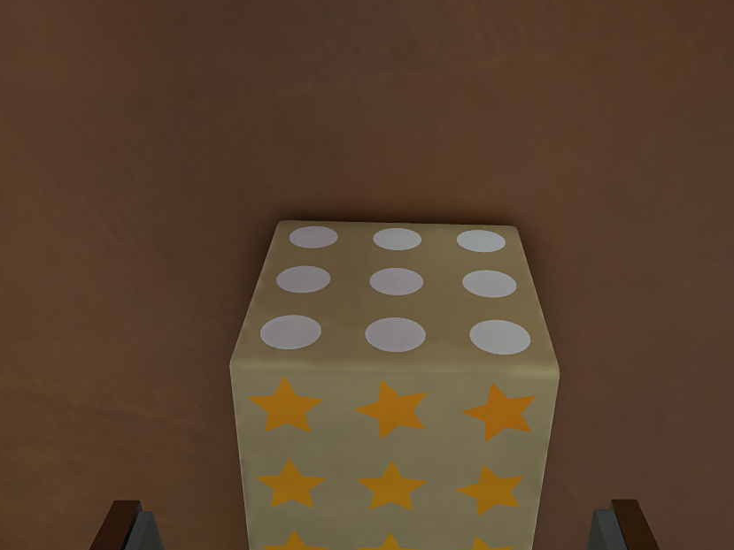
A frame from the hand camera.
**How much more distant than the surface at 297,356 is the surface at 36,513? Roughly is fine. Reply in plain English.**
Estimated 4 inches.

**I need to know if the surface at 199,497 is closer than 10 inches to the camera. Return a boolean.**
True

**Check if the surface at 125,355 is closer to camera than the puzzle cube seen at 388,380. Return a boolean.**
False

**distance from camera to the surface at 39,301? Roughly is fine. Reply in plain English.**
Estimated at 7 inches.

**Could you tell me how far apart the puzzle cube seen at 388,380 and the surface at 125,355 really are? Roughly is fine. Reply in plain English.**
About 4 inches, straight-line.

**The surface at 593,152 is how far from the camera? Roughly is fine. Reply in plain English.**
The camera is 6 inches from the surface at 593,152.

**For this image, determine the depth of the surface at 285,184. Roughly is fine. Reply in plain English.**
Roughly 6 inches from the viewpoint.

